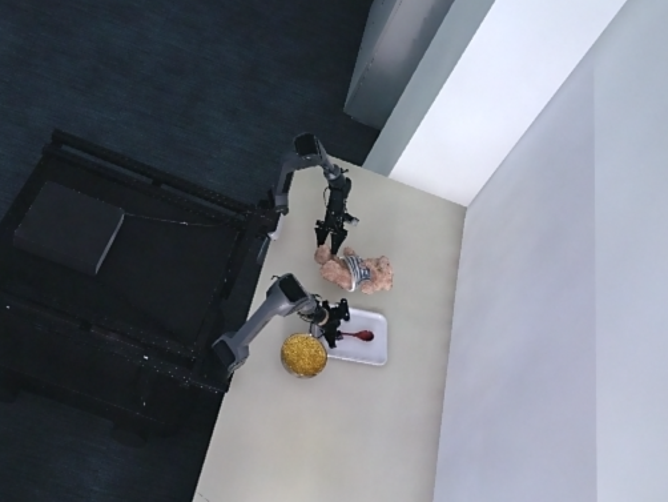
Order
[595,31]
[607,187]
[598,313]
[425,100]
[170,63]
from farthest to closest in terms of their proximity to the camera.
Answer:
[170,63], [425,100], [595,31], [607,187], [598,313]

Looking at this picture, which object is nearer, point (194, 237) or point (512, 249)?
point (512, 249)

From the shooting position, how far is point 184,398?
10.040 ft

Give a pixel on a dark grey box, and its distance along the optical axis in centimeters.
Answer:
(68, 225), 258.1 centimeters

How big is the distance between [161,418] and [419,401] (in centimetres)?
94.9

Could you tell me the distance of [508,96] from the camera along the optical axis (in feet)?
9.098

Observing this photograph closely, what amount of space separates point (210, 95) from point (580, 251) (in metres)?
2.507

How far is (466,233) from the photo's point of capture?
312.9 cm

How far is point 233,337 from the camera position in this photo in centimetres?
236.7

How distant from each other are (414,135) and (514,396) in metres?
1.141

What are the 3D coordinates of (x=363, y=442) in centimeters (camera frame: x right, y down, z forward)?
(9.3, 59.6, 257.8)

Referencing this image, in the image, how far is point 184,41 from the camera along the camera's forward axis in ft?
14.080

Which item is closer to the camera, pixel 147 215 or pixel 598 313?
pixel 598 313

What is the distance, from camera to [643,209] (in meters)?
1.890

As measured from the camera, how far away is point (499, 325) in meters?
2.484

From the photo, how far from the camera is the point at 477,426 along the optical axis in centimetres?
239.6

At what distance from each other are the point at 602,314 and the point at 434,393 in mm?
946

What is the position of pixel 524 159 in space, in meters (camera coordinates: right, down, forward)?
(0.644, -0.310, 2.771)

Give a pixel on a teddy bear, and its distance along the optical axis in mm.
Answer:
[366, 276], 2810 mm
